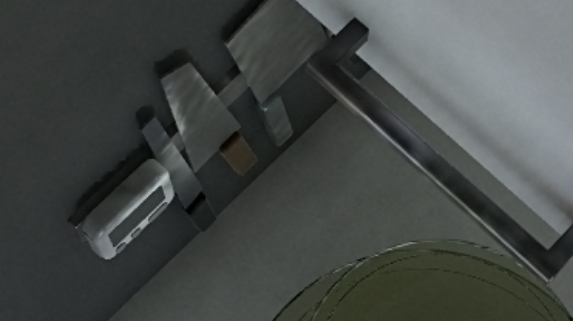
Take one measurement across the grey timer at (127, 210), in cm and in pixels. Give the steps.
True span ≈ 7.6 cm
Edges: (91, 245), (168, 172)
Span in pixels = √((168 - 91)² + (245 - 172)²) = 106 px
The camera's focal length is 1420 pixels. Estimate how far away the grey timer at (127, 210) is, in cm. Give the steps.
Distance from the camera = focal length · true span / span in pixels = 1420 · 7.6 / 106 = 101.8 cm
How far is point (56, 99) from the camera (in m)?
0.849
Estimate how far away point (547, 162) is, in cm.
70.0
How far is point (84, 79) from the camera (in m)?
0.859
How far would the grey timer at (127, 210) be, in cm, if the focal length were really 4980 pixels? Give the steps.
Distance from the camera = focal length · true span / span in pixels = 4980 · 7.6 / 106 = 357.1 cm
